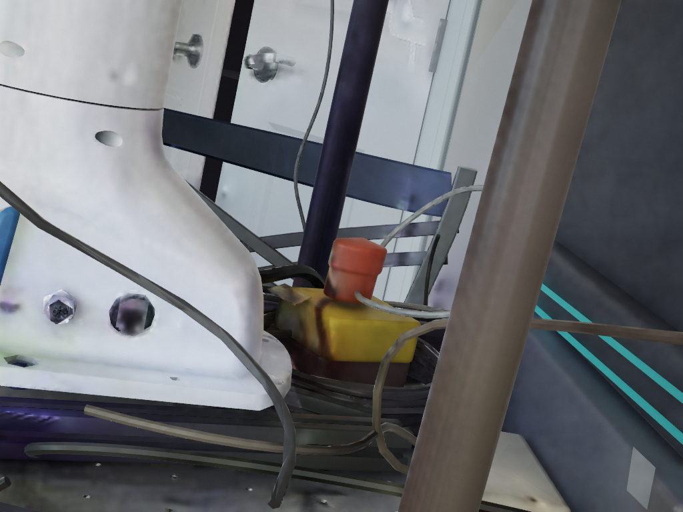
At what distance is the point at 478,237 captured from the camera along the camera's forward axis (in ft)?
1.281

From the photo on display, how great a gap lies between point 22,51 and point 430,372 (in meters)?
0.388

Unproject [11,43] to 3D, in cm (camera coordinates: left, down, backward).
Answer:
(16.6, -10.6, -57.8)

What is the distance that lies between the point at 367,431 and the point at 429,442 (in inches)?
10.06

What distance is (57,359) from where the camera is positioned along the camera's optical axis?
0.594 metres

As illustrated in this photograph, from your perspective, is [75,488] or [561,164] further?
[75,488]

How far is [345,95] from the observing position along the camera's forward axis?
3.063 feet

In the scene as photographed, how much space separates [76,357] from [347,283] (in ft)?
0.829

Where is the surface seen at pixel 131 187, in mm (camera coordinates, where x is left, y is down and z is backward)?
(109, -36, -600)

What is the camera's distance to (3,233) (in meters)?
0.571

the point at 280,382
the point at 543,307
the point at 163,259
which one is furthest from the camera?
the point at 543,307

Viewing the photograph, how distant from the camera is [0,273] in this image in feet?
1.892

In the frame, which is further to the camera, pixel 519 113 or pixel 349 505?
pixel 349 505

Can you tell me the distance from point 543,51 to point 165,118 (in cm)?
116.8

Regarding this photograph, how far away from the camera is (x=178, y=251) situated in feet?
1.979

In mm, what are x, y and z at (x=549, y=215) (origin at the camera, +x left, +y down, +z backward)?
(-69, -13, -380)

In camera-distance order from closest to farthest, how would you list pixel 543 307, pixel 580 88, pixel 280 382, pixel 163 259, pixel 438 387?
pixel 580 88
pixel 438 387
pixel 163 259
pixel 280 382
pixel 543 307

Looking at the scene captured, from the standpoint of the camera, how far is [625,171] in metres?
0.712

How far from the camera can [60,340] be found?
596mm

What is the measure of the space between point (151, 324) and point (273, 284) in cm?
88.7

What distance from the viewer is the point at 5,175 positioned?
58.2 cm

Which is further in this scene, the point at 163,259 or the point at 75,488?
the point at 163,259
